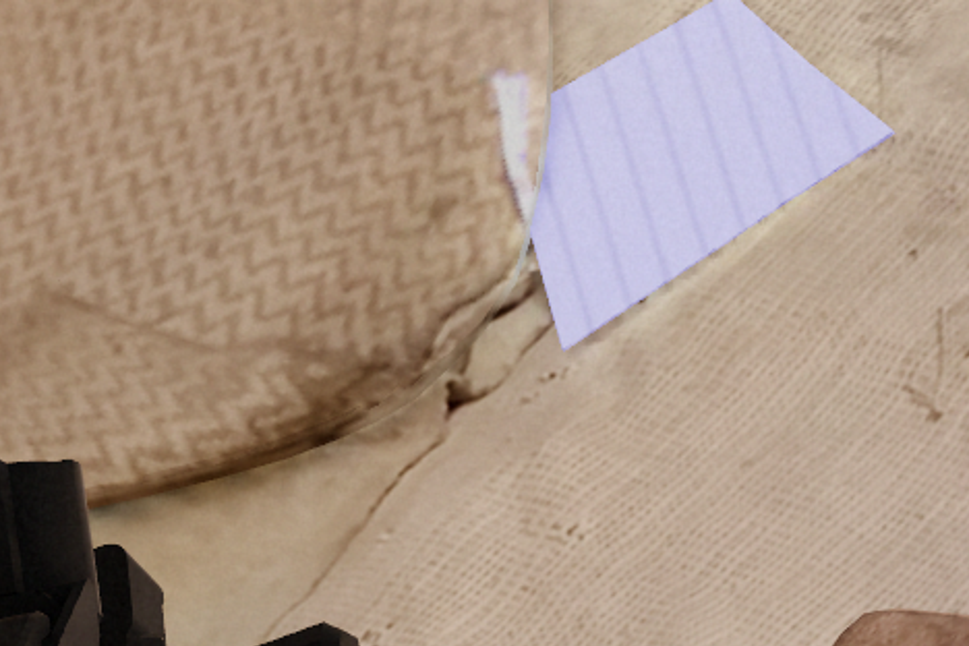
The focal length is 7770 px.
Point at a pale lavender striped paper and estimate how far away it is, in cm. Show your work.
Pixel: (601, 220)
Opposite edges: (532, 239), (804, 60)
Size in pixels = sqrt((804 - 532)^2 + (239 - 60)^2) = 326 px
Physical size ≈ 15.6 cm
Distance = focal length * physical size / size in pixels = 7770 * 15.6 / 326 = 371.8 cm
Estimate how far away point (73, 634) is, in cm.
290.0
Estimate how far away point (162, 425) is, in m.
3.605
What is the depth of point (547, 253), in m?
3.670
